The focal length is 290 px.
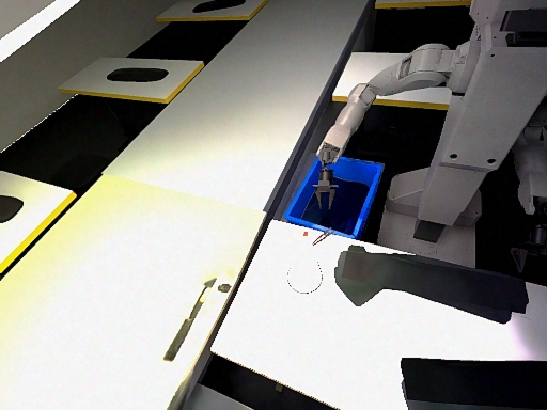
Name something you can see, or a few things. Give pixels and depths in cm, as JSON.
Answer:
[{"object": "black fabric panel", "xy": [502, 379], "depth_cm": 76.7}]

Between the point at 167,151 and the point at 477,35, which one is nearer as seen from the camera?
the point at 477,35

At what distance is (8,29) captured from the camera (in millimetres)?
291

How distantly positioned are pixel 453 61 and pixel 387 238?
1.009m

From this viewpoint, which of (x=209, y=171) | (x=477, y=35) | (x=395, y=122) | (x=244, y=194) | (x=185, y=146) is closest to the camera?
(x=477, y=35)

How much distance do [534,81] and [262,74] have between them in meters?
1.681

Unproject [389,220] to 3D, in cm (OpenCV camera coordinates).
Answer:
(70.8, 9.5, 174.1)

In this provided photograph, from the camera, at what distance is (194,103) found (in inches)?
79.43

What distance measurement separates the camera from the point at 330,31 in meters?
2.384

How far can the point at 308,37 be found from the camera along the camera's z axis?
237.6 cm

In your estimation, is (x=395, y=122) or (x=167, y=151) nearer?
(x=167, y=151)

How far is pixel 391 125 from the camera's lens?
2542mm

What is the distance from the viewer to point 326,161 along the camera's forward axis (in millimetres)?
1174

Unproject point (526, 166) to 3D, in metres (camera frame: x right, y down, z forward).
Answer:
(0.953, -0.147, 1.075)

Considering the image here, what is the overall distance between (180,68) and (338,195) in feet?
5.716

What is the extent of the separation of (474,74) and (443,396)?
0.930 metres

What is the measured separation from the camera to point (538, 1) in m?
0.774

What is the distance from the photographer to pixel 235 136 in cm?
171.0
